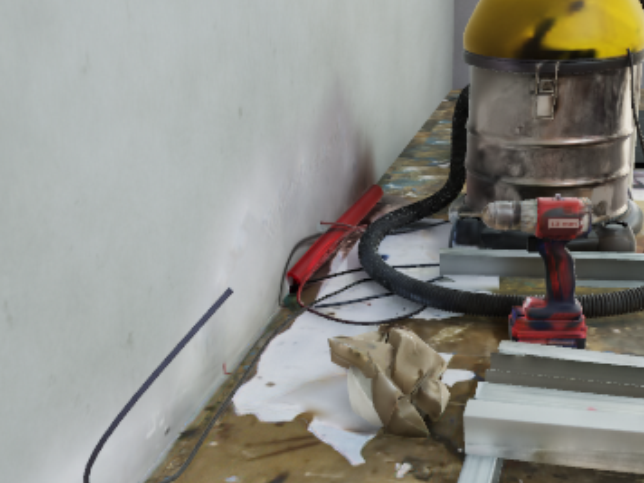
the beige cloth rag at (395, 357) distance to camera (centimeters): 123
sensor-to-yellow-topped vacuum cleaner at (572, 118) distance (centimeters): 164
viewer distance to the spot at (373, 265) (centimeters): 169
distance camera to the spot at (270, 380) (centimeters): 137
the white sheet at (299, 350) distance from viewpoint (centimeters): 147
